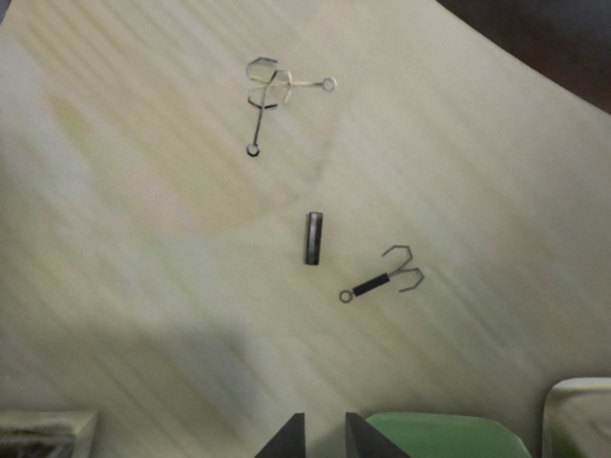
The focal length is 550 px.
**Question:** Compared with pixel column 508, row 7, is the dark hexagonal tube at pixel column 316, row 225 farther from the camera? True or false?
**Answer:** false

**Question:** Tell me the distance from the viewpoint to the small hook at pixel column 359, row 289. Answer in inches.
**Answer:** Approximately 6.9 in.

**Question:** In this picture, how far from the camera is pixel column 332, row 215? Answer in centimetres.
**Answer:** Looks like 17.7 cm.

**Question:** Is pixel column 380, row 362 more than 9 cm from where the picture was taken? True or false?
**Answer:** true

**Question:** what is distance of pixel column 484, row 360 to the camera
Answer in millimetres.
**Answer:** Looks like 181 mm.

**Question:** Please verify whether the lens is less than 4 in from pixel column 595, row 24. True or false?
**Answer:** false

